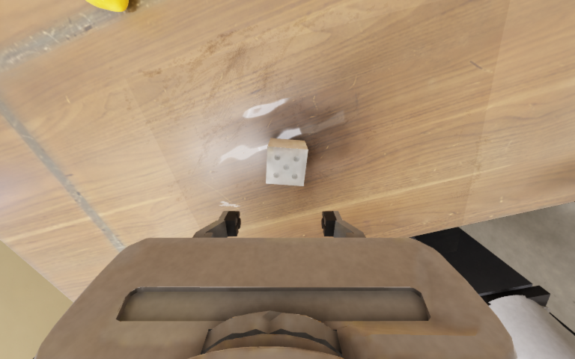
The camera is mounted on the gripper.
What's the depth to the spot at [493, 273]? -> roughly 47.1 centimetres
By how much does the camera's distance to the spot at [180, 41] exceed its distance to the spot at [501, 353]? -> roughly 17.6 centimetres
Note to self: check how much farther the spot at [547, 238] is from the camera than the spot at [221, 316]. -> roughly 66.0 centimetres
Find the distance between the spot at [82, 57] and the small white block seen at [287, 172]. -> roughly 30.9 centimetres
Determine the distance from the spot at [501, 353] to the spot at [493, 273]. -> roughly 62.8 centimetres
